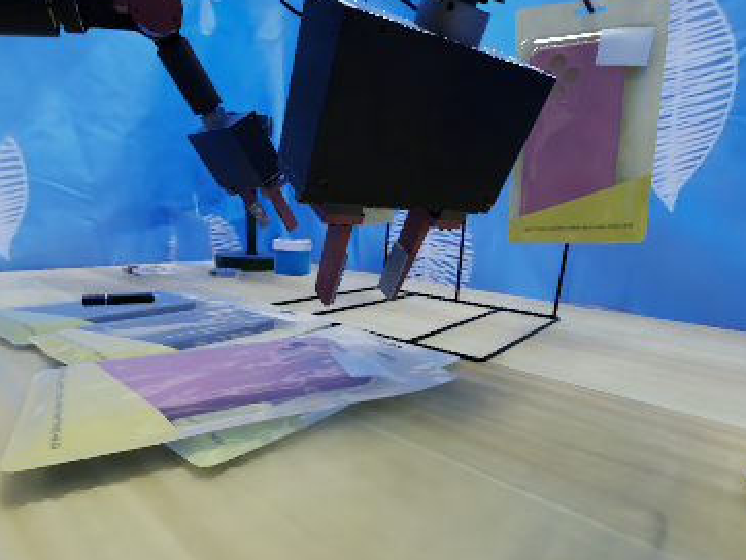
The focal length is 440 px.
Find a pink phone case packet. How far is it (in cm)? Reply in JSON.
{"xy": [172, 392], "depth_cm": 21.2}
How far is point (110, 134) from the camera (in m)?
0.67
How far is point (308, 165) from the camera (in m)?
0.22
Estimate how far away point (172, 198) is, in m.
0.78
